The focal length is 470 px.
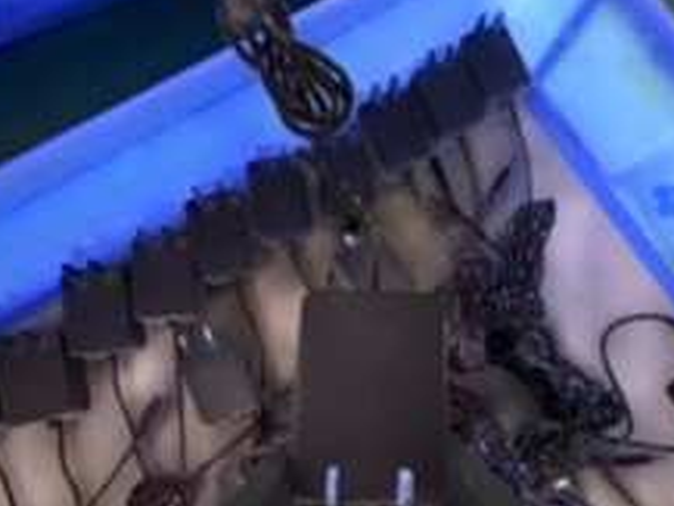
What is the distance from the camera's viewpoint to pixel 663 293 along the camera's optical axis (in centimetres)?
30.3

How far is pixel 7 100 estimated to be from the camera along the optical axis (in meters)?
0.327

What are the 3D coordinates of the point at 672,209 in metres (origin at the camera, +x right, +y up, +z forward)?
(0.213, 0.024, 0.291)

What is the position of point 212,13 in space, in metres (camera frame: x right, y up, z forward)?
(-0.082, 0.158, 0.354)

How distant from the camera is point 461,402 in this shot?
0.263 meters

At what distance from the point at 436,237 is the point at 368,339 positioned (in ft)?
0.704

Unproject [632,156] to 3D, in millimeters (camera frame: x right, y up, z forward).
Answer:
(191, 57, 301)

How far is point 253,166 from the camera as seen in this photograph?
11.29 inches

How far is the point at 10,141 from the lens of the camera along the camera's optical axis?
1.048 ft

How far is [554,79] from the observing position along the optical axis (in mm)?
331

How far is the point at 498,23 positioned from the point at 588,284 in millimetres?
176

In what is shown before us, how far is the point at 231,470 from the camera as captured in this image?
0.853ft

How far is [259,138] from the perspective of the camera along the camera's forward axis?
0.938 feet

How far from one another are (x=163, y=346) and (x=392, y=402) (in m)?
0.217

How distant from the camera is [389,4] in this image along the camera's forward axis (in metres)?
0.255
